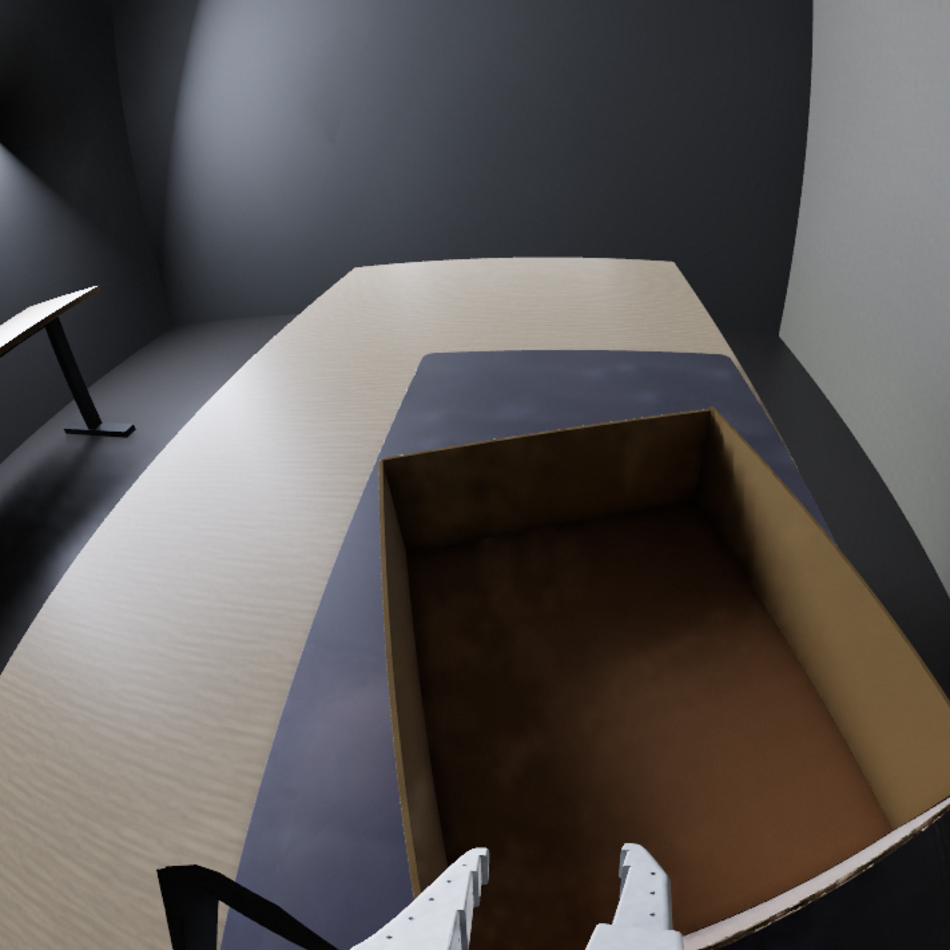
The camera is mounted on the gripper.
Where does pixel <456, 591> sit, left or right, with respect to the gripper? left
I need the distance between the fingertips and pixel <405, 708>. roughly 102 mm
In gripper coordinates, how is pixel <142, 931> offset from the fingertips? left: 216 mm, then down: 128 mm, then forward: 35 mm
How much approach distance remains between the fingertips and pixel <456, 591>? roughly 212 mm
